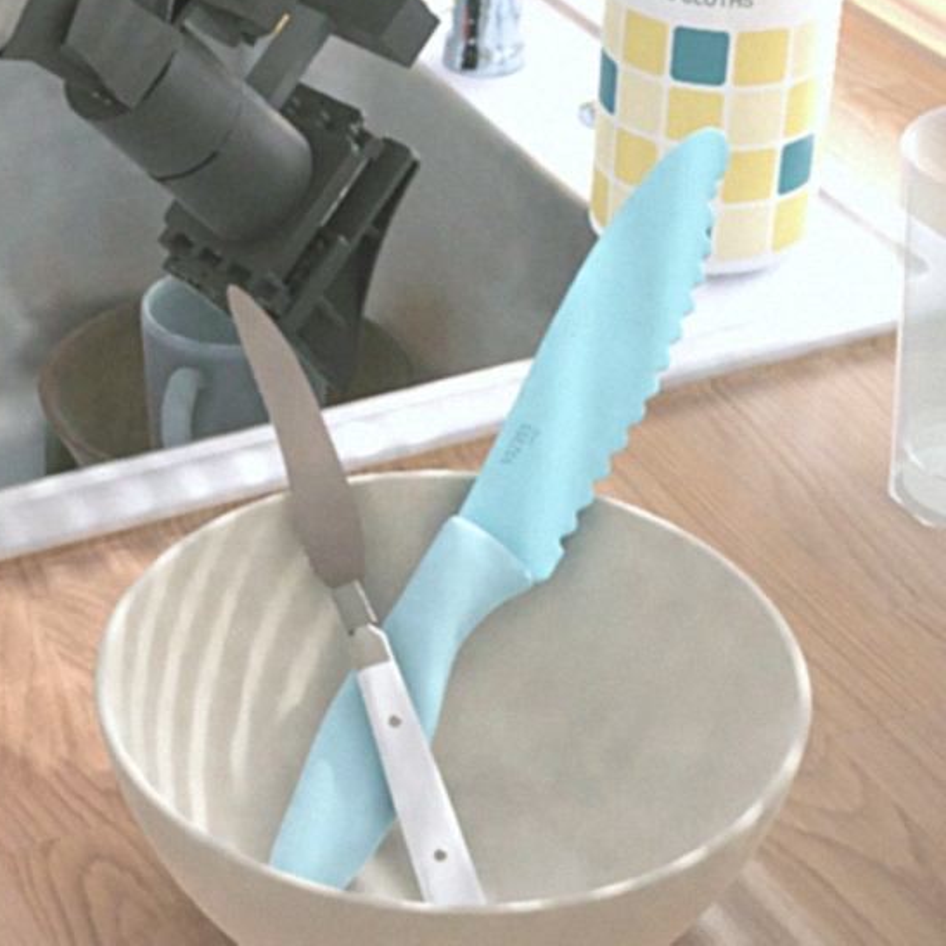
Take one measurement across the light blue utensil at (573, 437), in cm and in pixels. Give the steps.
True size ≈ 3.4 cm
Edges: (513, 404), (608, 457)
Size in pixels = √((608 − 513)² + (457 − 404)²) = 109 px
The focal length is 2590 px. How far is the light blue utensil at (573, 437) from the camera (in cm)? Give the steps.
Depth = focal length × true size / size in pixels = 2590 × 3.4 / 109 = 80.8 cm
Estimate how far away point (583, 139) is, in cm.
115.4
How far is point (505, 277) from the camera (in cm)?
117.8
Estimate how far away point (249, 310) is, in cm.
80.5
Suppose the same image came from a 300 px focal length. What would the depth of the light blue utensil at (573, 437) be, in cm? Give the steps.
Depth = focal length × true size / size in pixels = 300 × 3.4 / 109 = 9.4 cm
